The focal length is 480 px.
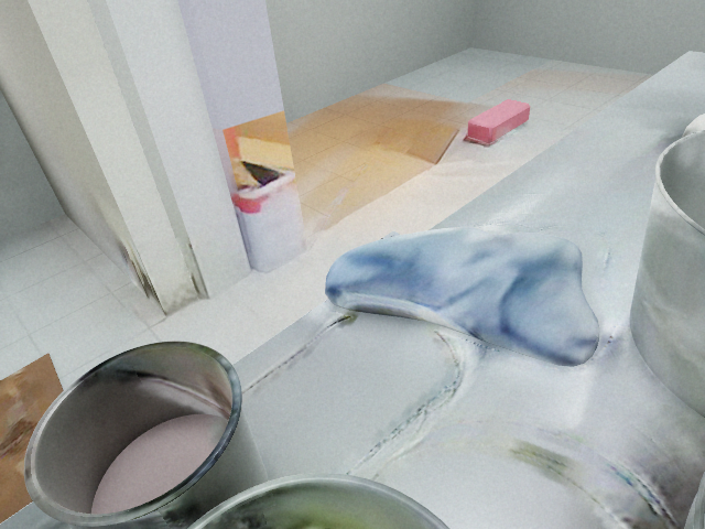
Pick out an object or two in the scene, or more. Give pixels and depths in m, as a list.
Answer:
- blue cloth [544, 310]: 0.396 m

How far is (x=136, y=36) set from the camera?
4.180 ft

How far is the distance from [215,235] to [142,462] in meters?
1.453

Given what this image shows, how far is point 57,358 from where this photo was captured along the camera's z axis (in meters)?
1.624

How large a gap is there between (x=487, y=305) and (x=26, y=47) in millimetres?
1526

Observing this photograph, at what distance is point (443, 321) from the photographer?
42.5 cm

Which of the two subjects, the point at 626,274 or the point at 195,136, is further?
the point at 195,136

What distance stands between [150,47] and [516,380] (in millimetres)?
1339

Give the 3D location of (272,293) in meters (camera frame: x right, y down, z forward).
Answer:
(-0.298, 0.109, 1.798)

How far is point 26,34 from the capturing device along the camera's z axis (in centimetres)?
127.4

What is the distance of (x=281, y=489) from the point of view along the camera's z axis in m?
0.246

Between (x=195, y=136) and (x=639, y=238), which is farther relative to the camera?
(x=195, y=136)

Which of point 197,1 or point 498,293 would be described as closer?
point 498,293

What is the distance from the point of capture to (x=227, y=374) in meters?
0.279

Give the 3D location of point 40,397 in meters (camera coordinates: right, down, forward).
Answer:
(-0.967, 0.411, 1.492)

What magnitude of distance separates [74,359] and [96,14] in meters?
1.067

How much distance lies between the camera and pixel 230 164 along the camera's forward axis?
1605 millimetres

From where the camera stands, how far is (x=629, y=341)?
1.317ft
